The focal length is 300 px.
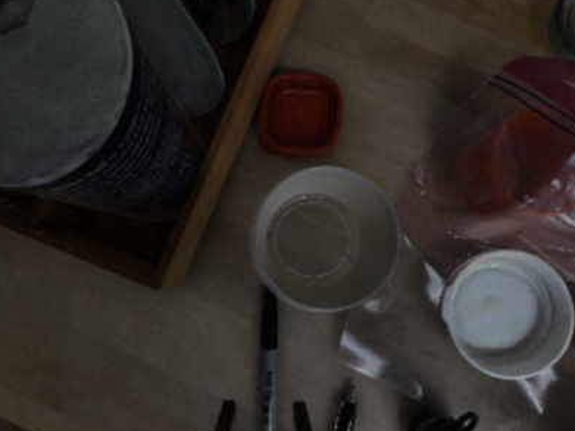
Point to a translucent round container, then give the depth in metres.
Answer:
(302,244), 0.246 metres

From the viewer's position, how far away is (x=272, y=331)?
0.227 metres

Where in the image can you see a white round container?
[512,294]

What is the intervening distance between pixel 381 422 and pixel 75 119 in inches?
11.20

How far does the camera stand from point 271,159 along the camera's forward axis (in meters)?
0.255

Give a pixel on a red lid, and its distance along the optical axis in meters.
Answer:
(305, 116), 0.255 meters

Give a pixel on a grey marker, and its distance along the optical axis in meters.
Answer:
[271,399], 0.222 meters

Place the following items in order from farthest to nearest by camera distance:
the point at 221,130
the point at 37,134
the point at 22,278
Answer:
the point at 22,278, the point at 221,130, the point at 37,134

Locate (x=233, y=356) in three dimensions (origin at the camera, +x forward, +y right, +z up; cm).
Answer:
(23.5, -4.6, -11.7)

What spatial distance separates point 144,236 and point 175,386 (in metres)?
0.126

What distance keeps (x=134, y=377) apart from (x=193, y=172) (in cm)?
17.6

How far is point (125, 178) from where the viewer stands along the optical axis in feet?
0.423

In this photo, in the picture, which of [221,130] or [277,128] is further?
[277,128]

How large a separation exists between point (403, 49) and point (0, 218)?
331mm

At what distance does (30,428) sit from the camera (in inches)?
8.59

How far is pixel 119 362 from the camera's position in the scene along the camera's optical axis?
0.750 feet

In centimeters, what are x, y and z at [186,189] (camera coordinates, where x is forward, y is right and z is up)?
(19.5, -6.8, 1.7)

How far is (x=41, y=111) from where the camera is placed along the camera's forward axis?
9.9cm

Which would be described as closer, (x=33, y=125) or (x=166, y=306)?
(x=33, y=125)

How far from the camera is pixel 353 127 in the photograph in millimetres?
263

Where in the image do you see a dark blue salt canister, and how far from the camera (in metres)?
(147, 181), 0.146 metres

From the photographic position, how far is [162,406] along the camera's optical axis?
227 mm
